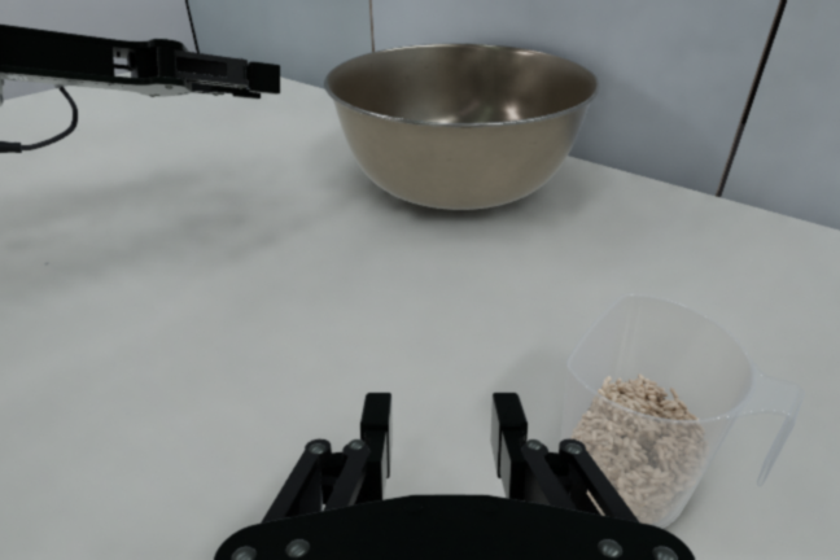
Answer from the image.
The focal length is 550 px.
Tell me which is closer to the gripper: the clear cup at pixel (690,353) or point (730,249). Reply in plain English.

Checking the clear cup against point (730,249), the one nearer my gripper is the clear cup.

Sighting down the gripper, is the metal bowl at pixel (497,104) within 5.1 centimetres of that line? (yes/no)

No.

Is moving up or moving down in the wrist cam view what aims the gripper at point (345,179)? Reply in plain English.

To face point (345,179) head-on, the arm should shift in its camera frame up.

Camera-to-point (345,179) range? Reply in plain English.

The distance from the camera to point (345,179) is 50.3 centimetres.

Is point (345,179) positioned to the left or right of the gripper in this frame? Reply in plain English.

Measured against the claw, point (345,179) lies left.

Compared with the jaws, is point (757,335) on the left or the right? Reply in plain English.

Measured against the claw, point (757,335) lies right.

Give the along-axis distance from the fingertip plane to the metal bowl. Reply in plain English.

The approach depth from the fingertips to the metal bowl is about 42.1 centimetres.

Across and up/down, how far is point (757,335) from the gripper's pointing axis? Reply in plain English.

To center point (757,335) on the tool axis, the gripper moves 19.3 centimetres to the right and 3.6 centimetres down.

